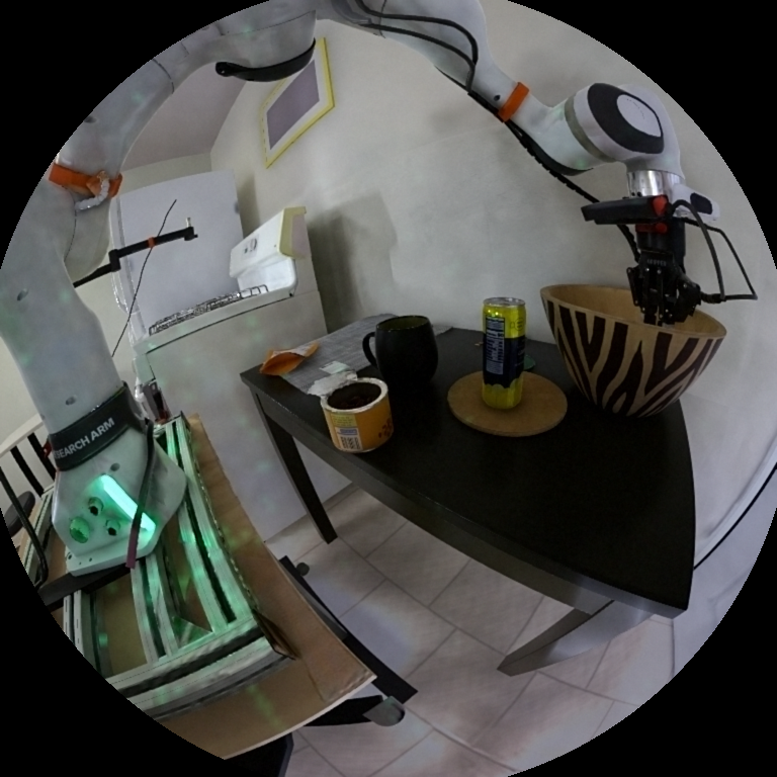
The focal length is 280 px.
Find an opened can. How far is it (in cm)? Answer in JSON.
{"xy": [373, 427], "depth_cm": 32.7}
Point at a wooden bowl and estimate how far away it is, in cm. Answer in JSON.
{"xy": [610, 368], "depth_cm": 25.7}
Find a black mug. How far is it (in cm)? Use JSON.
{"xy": [412, 367], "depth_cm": 41.7}
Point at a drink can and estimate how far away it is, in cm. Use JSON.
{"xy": [510, 361], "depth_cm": 32.3}
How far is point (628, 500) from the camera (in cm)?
19.2
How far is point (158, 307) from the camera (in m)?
1.065
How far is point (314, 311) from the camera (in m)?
0.916
